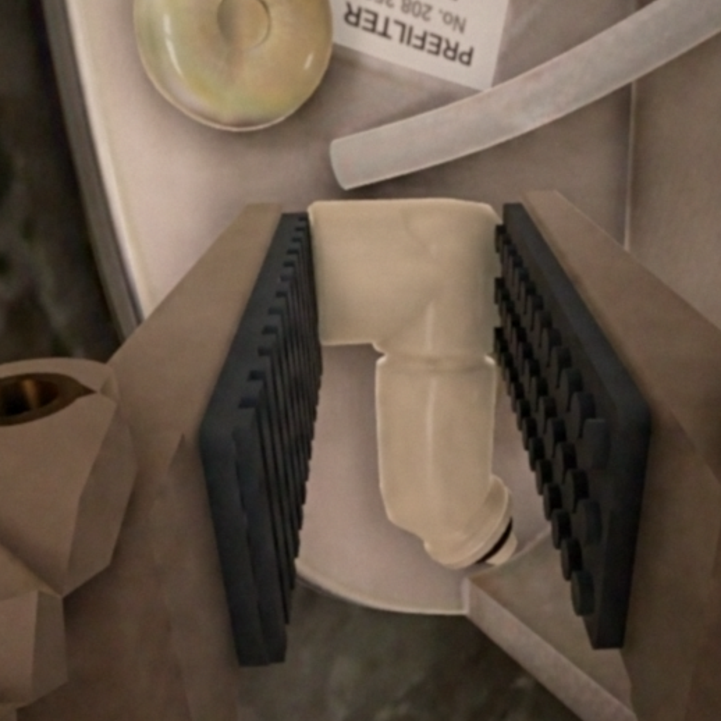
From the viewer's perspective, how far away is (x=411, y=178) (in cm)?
12.9

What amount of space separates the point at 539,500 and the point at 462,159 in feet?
0.195

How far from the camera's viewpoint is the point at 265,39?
10.2cm

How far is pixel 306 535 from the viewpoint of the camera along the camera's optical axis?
0.437 ft

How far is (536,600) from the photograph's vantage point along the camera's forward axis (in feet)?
0.444

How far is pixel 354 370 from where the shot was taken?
0.431ft

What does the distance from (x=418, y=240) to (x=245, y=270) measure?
0.091 ft

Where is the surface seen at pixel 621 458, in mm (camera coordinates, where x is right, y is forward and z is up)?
(16, 51, -6)

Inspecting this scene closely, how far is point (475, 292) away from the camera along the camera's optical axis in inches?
3.93

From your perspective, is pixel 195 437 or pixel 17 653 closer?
pixel 17 653

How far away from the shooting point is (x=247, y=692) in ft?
0.593

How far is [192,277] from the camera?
0.076m

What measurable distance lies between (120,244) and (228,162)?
18 millimetres

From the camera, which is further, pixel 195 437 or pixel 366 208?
pixel 366 208

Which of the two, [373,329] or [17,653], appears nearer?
[17,653]

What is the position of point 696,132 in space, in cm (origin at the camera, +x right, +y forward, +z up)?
(4.9, 12.9, 3.3)

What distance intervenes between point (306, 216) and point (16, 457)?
0.065 meters
